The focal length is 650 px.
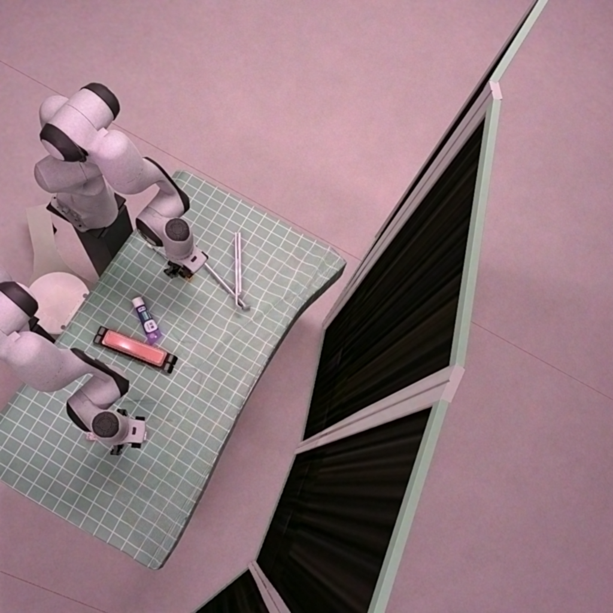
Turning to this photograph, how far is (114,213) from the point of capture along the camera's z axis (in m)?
2.210

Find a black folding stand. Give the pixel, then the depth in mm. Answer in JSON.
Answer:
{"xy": [166, 365], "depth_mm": 2113}

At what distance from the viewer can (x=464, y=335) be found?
1076 millimetres

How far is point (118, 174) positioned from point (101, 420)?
0.641 meters

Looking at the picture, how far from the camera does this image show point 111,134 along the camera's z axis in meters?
1.597

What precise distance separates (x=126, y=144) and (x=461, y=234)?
0.871m

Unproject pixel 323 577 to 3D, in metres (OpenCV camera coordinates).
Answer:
(0.036, 0.574, 1.373)

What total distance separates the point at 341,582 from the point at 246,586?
3.875 feet

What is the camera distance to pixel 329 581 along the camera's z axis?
130.8cm

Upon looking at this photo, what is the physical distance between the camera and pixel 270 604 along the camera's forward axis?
1.745 metres

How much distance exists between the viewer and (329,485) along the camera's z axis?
5.684ft

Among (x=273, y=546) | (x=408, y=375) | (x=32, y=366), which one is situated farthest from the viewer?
(x=273, y=546)

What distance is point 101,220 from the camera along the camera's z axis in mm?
2178

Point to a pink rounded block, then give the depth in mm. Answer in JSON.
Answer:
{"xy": [127, 343], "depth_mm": 2095}

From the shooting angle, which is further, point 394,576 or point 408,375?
point 408,375

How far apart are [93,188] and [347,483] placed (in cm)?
118.5

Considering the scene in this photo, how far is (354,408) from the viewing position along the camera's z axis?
184.3 cm

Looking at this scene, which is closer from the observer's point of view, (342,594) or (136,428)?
(342,594)

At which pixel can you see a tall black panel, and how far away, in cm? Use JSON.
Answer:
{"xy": [349, 458], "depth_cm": 161.9}

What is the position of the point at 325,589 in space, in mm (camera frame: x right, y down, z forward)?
(38, 574, 1314)
